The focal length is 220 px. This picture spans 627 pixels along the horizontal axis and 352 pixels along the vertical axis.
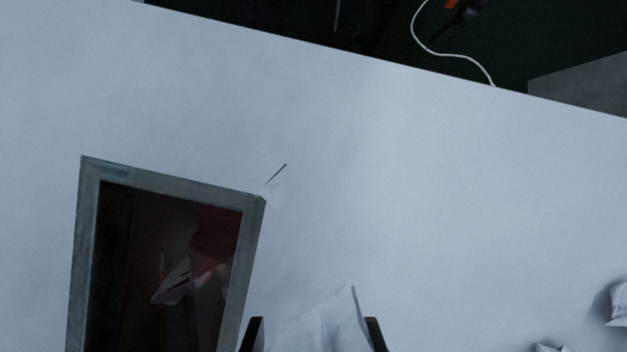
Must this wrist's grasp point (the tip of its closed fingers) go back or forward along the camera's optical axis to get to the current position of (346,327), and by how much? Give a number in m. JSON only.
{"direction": "back", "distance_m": 0.035}

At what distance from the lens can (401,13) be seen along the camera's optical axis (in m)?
0.95

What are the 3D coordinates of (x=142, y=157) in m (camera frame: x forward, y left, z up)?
(0.194, 0.149, 0.016)

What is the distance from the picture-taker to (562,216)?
0.20m

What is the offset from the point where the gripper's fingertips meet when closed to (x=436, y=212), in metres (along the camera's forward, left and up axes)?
(0.063, -0.111, 0.057)

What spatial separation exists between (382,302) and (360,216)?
0.09 meters

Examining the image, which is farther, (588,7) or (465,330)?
(588,7)

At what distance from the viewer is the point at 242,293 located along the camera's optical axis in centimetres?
20.9

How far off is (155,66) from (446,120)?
0.25 meters

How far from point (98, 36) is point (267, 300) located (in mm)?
269

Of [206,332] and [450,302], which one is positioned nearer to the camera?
[450,302]

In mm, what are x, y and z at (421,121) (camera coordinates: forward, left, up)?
(188, -92, 46)

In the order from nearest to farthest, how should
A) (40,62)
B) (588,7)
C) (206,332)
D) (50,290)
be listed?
1. (40,62)
2. (50,290)
3. (206,332)
4. (588,7)

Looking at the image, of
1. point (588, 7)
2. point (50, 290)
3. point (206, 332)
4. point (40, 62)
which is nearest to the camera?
point (40, 62)

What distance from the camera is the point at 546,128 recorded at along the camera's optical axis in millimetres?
188

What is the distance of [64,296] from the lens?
21.3 cm

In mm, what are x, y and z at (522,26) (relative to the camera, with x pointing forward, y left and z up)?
(956, -901, 645)

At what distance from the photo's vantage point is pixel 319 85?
184 mm

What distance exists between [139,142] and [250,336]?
0.18m

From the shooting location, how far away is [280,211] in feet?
0.66

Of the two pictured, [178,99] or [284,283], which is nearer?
[178,99]

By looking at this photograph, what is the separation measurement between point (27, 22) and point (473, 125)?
37.5 centimetres

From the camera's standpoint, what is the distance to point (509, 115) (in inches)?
7.36

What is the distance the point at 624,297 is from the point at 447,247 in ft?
0.51

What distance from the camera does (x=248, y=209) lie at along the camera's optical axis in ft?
0.65

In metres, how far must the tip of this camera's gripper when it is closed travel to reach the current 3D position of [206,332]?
0.41

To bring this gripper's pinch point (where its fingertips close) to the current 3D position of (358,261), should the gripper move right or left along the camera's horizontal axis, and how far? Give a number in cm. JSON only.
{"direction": "right", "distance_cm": 4.2}
